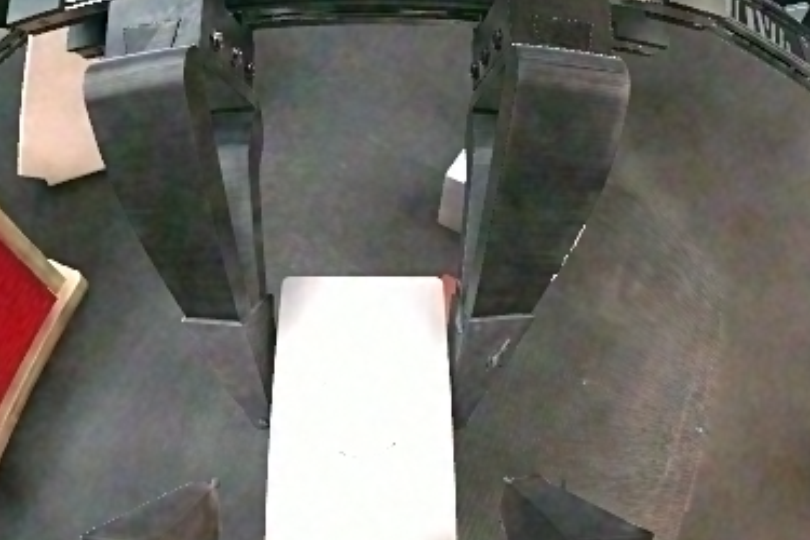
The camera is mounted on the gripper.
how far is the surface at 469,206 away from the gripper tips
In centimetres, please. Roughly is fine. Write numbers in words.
Seven centimetres

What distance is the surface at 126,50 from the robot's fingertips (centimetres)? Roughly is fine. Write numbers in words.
Ten centimetres

